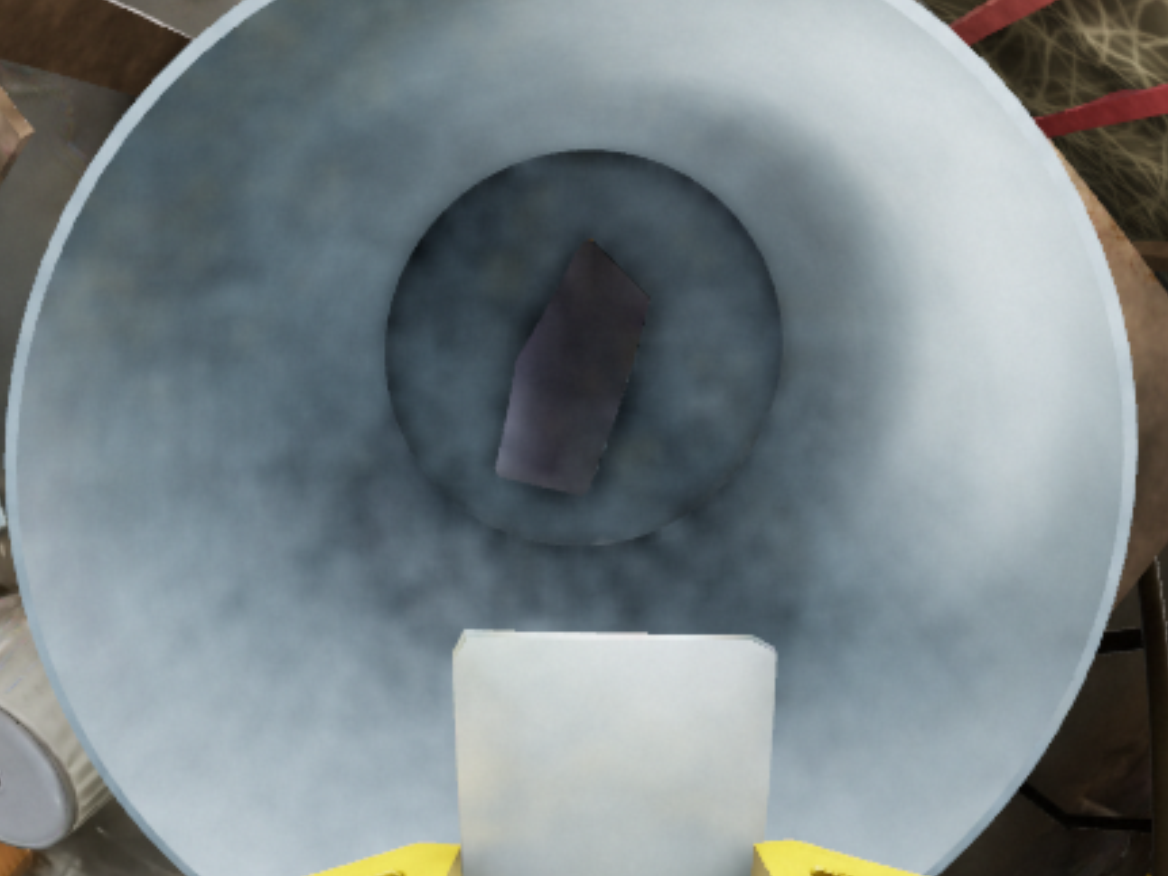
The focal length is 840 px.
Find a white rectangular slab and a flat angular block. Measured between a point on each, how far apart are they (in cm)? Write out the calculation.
White rectangular slab: pixel (638, 825), depth ≈ 7.4 cm
Flat angular block: pixel (602, 345), depth ≈ 34.4 cm
Gap across the image ≈ 7.6 cm
Depth gap = 34.4 - 7.4 = 27.0 cm
Straight-line distance = sqrt(gap across the image^2 + depth gap^2) = sqrt(7.6^2 + 27.0^2) = 28.0 cm
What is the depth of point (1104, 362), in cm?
12.9
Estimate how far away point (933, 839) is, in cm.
15.2
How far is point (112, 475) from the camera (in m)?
0.165
